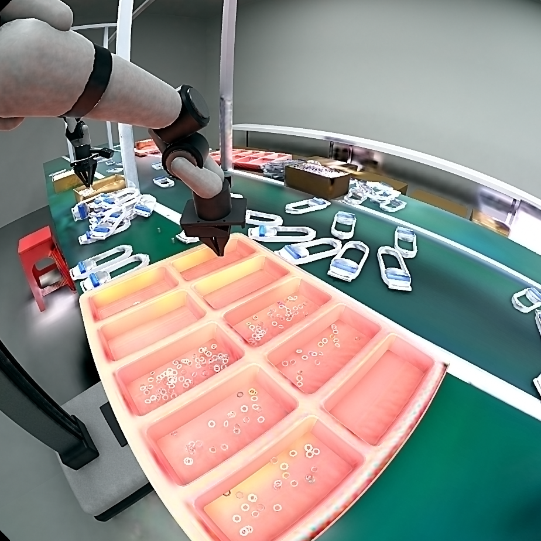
What's the camera depth reading for the grey metal post located at <122, 31> in m? Answer in JSON.

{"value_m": 0.495}

Estimate the camera's range to the pink tray located at <267, 389>. Report lengths in m. Answer in JSON.

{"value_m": 0.274}

What's the depth of the red plastic stool located at <31, 250> in this frame in m? Answer in JSON.

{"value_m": 1.245}

